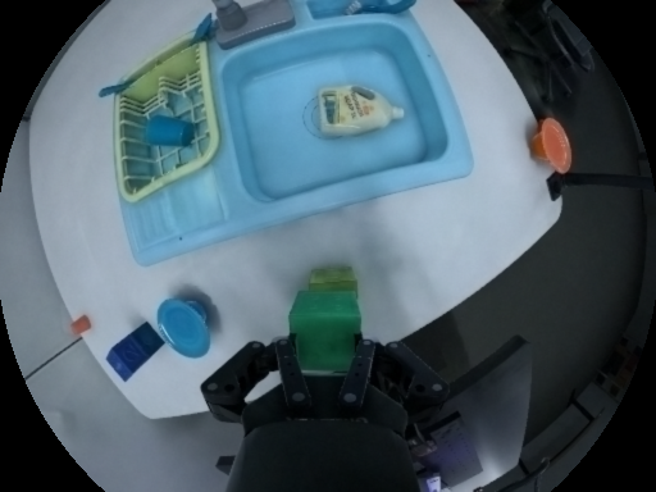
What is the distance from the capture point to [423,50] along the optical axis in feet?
0.531

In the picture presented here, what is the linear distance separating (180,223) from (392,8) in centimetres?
32.3

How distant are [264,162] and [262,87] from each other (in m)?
0.098

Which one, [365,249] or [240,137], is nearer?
[240,137]

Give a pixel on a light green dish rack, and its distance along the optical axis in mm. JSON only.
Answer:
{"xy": [146, 87], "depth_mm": 174}

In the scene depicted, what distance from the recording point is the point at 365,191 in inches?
7.42

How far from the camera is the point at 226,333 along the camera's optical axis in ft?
1.058

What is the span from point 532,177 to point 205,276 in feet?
1.862

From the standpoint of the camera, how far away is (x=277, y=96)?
22.4cm

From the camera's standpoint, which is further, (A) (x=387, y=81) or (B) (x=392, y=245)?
(B) (x=392, y=245)

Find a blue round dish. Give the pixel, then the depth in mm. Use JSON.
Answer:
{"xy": [185, 327], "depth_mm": 273}

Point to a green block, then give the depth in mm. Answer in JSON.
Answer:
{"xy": [318, 314], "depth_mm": 164}

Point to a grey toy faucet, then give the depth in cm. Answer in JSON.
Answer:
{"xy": [263, 24], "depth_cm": 14.3}

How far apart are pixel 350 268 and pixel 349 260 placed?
0.012 meters

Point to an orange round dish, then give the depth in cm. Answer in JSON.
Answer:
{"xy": [551, 133], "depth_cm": 22.0}

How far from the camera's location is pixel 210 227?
0.192 m

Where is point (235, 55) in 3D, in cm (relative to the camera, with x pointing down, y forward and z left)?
(-19.9, 16.6, 9.7)

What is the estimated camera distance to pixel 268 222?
19.2cm

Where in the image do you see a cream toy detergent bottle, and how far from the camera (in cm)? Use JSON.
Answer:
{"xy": [337, 108], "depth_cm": 20.6}

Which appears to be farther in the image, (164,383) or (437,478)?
(164,383)

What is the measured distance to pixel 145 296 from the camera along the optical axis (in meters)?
0.312

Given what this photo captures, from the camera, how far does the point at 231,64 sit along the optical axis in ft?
0.571

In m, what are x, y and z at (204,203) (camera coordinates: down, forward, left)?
(-0.040, 0.190, 0.115)
